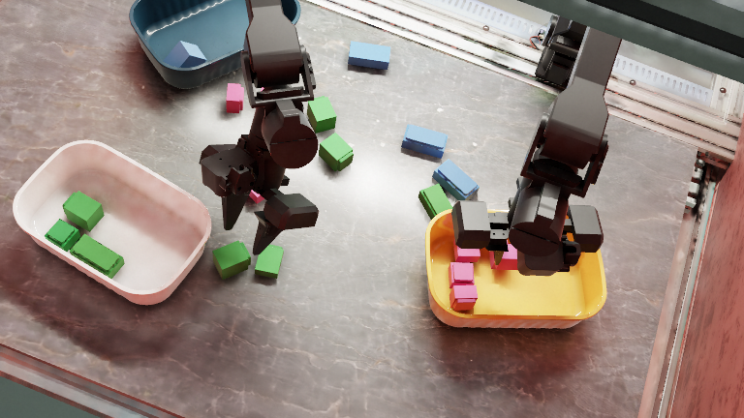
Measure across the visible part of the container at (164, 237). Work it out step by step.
Real span ≈ 25.5 cm
Edge pixels: (36, 170), (192, 268)
Span in pixels = √((192 - 36)² + (268 - 170)²) = 184 px
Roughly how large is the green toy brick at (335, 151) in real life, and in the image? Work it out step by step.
Real span ≈ 5.2 cm
Edge pixels: (324, 140), (349, 165)
Span in pixels = √((349 - 324)² + (165 - 140)²) = 35 px
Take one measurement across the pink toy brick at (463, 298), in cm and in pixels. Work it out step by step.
Real span ≈ 3.9 cm
Edge pixels: (449, 298), (477, 298)
Span in pixels = 477 - 449 = 28 px
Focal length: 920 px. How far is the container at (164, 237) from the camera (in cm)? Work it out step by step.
Depth = focal length × real span / span in pixels = 920 × 25.5 / 184 = 127.5 cm
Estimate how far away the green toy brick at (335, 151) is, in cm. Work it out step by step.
Depth = focal length × real span / span in pixels = 920 × 5.2 / 35 = 136.7 cm
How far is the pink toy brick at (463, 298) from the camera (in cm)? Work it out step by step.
Depth = focal length × real span / span in pixels = 920 × 3.9 / 28 = 128.1 cm
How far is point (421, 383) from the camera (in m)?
1.210
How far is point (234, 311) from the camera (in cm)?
122.8
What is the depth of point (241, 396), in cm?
117.2
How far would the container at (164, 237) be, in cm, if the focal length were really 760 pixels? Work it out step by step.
Depth = focal length × real span / span in pixels = 760 × 25.5 / 184 = 105.3 cm
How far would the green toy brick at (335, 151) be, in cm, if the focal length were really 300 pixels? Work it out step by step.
Depth = focal length × real span / span in pixels = 300 × 5.2 / 35 = 44.6 cm
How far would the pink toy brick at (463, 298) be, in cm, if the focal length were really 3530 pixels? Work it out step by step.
Depth = focal length × real span / span in pixels = 3530 × 3.9 / 28 = 491.7 cm
